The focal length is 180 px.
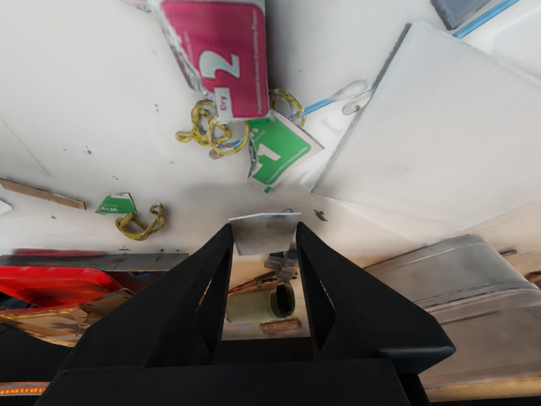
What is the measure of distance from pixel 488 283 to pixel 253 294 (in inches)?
7.11

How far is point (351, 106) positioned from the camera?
0.272 ft

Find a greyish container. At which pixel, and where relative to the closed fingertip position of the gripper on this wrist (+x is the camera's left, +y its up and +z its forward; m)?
[427, 265], offset (-0.137, -0.036, 0.037)

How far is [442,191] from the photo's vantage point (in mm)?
120

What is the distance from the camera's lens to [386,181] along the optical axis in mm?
114

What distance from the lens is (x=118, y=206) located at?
119 mm

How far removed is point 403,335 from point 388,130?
0.088 metres

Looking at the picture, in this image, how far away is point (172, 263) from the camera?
148 mm

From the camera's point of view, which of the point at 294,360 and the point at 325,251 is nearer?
the point at 325,251

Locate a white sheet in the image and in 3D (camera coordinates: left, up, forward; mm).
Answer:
[465,147], at (-107, 30, 100)

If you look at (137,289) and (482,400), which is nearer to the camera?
(137,289)

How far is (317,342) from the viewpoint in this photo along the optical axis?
83 mm

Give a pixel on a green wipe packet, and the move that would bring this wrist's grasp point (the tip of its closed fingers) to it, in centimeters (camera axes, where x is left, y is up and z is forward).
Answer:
(279, 144), offset (-0.8, 4.7, -2.4)

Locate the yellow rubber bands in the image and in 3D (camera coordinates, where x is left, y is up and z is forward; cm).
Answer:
(146, 233), at (9.0, -2.2, 13.2)

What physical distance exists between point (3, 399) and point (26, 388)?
645 millimetres

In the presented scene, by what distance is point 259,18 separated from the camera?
64 millimetres

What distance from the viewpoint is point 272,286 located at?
163 millimetres

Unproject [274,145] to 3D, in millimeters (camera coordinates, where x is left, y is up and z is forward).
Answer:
(-2, 29, 93)

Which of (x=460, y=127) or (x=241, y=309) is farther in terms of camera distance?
(x=241, y=309)

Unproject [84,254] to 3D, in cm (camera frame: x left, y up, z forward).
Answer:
(15.2, -4.2, 14.9)
